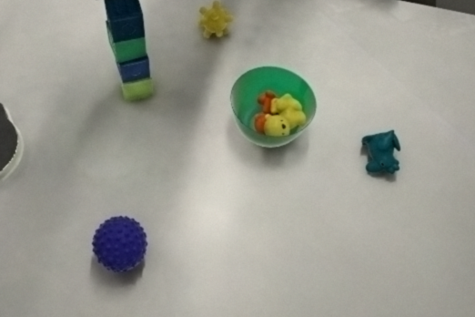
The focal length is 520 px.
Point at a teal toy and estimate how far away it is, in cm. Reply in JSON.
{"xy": [383, 144], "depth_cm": 92.0}
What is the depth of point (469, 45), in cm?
112.1
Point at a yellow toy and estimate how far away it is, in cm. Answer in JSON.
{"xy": [285, 109], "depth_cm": 93.2}
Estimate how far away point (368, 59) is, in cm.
108.8
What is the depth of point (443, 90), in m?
1.054
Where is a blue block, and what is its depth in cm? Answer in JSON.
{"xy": [131, 23], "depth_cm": 84.6}
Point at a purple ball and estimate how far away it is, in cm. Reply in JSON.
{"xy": [111, 249], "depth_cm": 77.3}
